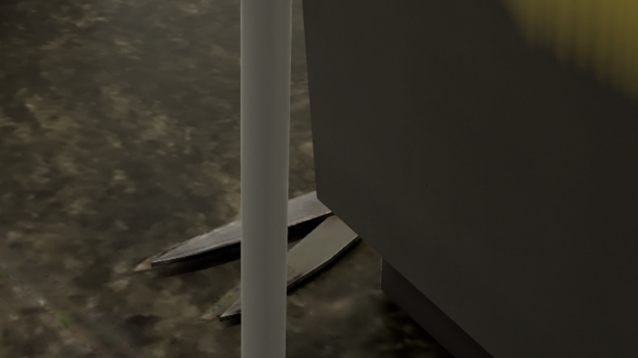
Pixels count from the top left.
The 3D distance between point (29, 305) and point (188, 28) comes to 0.21m.
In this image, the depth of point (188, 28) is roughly 0.57m.
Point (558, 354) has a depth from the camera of 0.29m.
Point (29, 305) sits 0.40m from the camera.
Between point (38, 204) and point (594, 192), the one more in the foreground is point (594, 192).
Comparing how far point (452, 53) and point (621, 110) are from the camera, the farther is point (452, 53).
